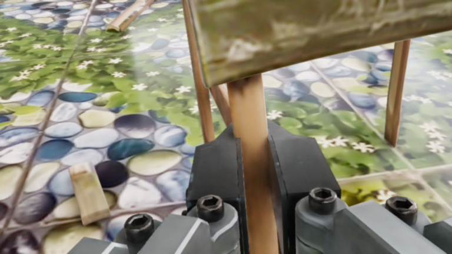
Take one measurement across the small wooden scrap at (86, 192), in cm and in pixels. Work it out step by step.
Actual size ≈ 2.5 cm
Opposite edges: (75, 196), (101, 188)
Size in pixels = √((101 - 75)² + (196 - 188)²) = 27 px
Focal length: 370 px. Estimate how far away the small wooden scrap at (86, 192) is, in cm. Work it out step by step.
Depth = focal length × actual size / size in pixels = 370 × 2.5 / 27 = 34.3 cm
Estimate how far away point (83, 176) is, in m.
0.373
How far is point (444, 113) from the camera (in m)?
0.495
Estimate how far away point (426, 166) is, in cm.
40.4
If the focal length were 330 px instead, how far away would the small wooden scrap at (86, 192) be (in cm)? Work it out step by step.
Depth = focal length × actual size / size in pixels = 330 × 2.5 / 27 = 30.6 cm
